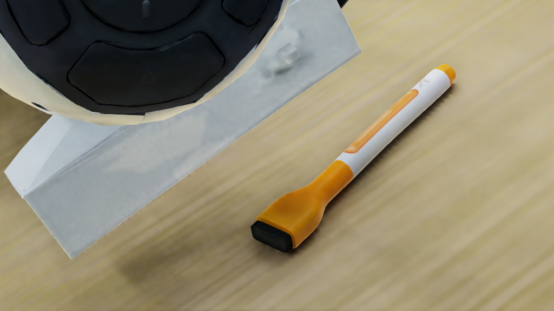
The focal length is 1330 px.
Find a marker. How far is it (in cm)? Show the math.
Location: (417, 102)
Opposite edges: (388, 109), (405, 127)
Size in pixels = sqrt((405 - 388)^2 + (127 - 109)^2) = 25 px
Actual size: about 1.0 cm
Distance = focal length * actual size / size in pixels = 1330 * 1.0 / 25 = 53.2 cm
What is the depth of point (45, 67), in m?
0.289
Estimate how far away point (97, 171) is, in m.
0.465
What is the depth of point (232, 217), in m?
0.522
